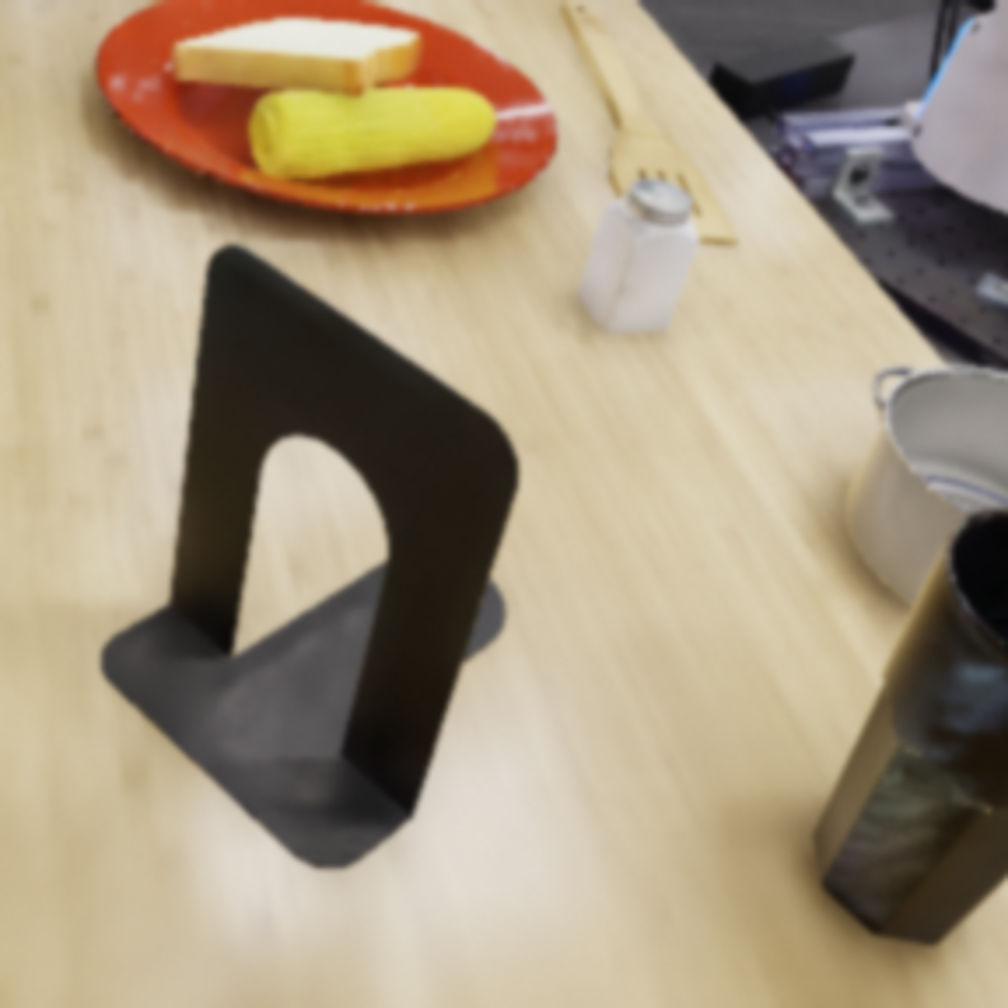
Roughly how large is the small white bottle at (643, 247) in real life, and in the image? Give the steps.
True size ≈ 7.4 cm
Opposite edges: (616, 332), (665, 182)
Size in the image = √((665 - 616)² + (332 - 182)²) = 158 px
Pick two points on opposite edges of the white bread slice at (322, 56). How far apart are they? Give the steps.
True size ≈ 13.2 cm
Opposite edges: (175, 42), (416, 66)
Size in the image = √((416 - 175)² + (66 - 42)²) = 242 px
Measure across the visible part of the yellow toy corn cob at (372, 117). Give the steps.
True size ≈ 4.1 cm
Opposite edges: (371, 87), (374, 167)
Size in the image = √((374 - 371)² + (167 - 87)²) = 80 px
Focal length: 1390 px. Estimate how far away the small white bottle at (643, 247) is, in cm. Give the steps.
Distance = focal length × true size / size in the image = 1390 × 7.4 / 158 = 65.1 cm
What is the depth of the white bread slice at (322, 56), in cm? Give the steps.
Distance = focal length × true size / size in the image = 1390 × 13.2 / 242 = 75.8 cm
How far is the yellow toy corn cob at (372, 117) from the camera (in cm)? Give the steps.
Distance = focal length × true size / size in the image = 1390 × 4.1 / 80 = 71.2 cm
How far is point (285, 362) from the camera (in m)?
0.399
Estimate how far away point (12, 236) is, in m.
0.654
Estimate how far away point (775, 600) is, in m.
0.554
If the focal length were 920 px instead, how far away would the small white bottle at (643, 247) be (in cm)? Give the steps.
Distance = focal length × true size / size in the image = 920 × 7.4 / 158 = 43.1 cm
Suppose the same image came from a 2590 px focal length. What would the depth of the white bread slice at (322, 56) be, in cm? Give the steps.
Distance = focal length × true size / size in the image = 2590 × 13.2 / 242 = 141.3 cm
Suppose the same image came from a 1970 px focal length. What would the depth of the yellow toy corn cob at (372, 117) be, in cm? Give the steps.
Distance = focal length × true size / size in the image = 1970 × 4.1 / 80 = 101.0 cm
